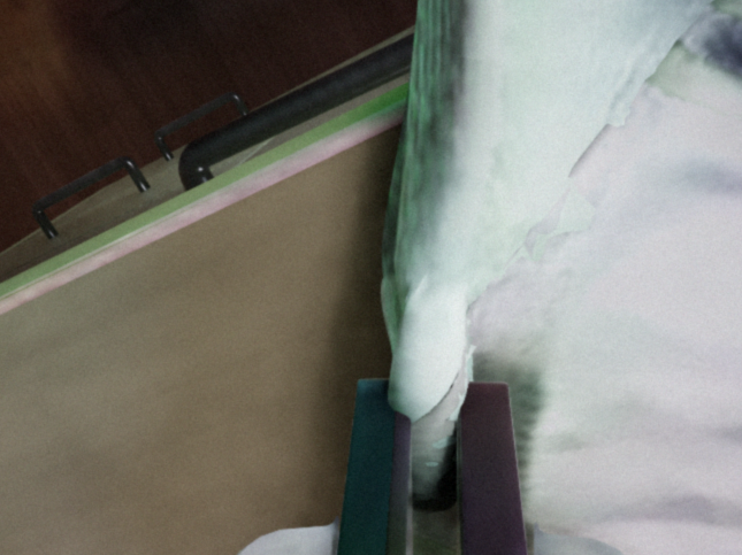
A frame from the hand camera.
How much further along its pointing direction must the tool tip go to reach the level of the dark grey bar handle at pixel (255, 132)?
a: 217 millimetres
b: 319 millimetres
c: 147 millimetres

c

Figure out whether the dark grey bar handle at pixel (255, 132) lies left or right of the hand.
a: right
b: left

b

